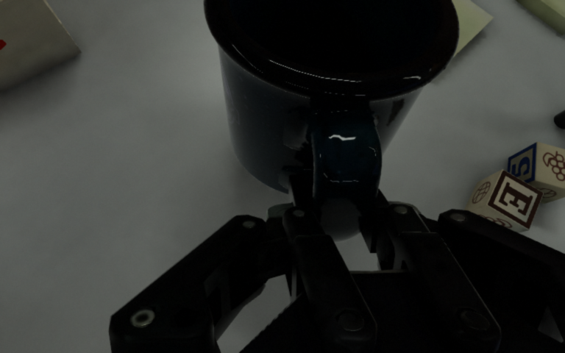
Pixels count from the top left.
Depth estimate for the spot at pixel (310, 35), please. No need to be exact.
About 0.21 m.
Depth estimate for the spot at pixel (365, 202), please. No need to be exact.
About 0.13 m.
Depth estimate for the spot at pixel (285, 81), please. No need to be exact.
About 0.12 m.
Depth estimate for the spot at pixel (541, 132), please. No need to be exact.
About 0.27 m.
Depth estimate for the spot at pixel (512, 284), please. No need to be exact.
About 0.11 m.
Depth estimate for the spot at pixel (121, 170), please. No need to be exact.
About 0.24 m.
